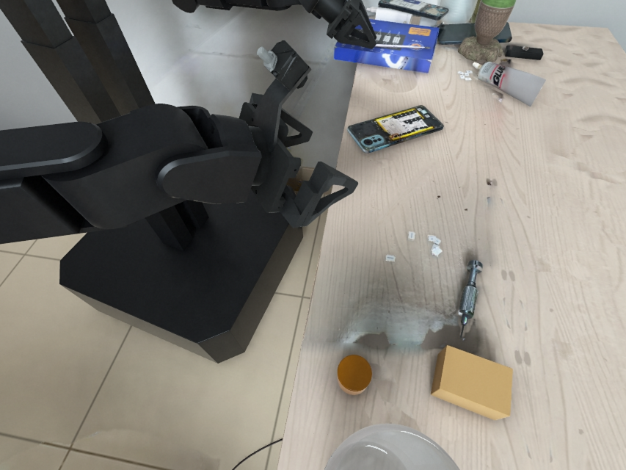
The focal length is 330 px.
[INFO] distance camera to the small tan block at 475,377 (cm): 32.8
[INFO] the black rectangular box at 533,55 distance from lens (cm): 72.5
[INFO] sensor-to-brown textured container at 495,9 distance (cm): 65.6
[INFO] the spot at pixel 390,45 distance to camera (cm): 71.4
[INFO] farther of the grey glue tube at 522,87 and the spot at pixel 202,241: spot at pixel 202,241
[INFO] point-to-point distance the opened smartphone at 392,125–the black rectangular box at 533,55 (cm): 41.7
